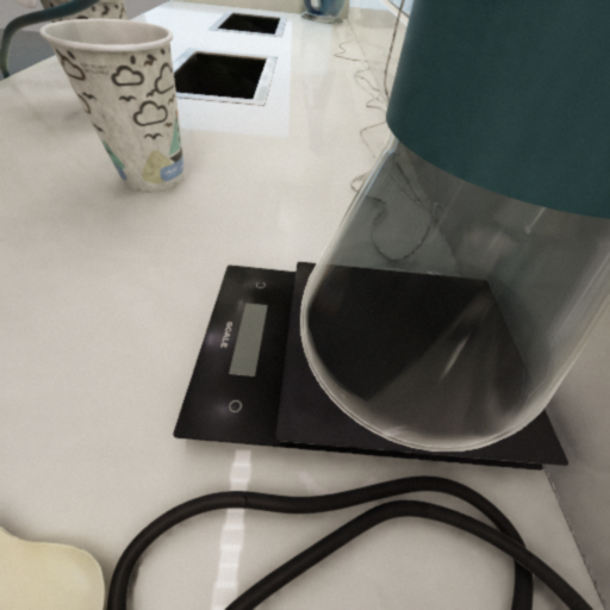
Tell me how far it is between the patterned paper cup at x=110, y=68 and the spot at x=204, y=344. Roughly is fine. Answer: ~0.21 metres
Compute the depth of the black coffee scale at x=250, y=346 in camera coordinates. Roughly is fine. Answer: The black coffee scale at x=250, y=346 sits about 0.18 metres away.
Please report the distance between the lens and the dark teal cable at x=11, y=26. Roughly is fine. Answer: The dark teal cable at x=11, y=26 sits about 0.34 metres away.
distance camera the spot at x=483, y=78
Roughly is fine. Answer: About 0.06 metres from the camera.
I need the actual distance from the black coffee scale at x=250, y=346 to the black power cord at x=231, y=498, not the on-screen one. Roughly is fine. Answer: About 0.07 metres apart.
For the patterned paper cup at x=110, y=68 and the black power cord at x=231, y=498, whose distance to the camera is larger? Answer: It would be the patterned paper cup.
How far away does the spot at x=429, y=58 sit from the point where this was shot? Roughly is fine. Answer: 0.07 metres.
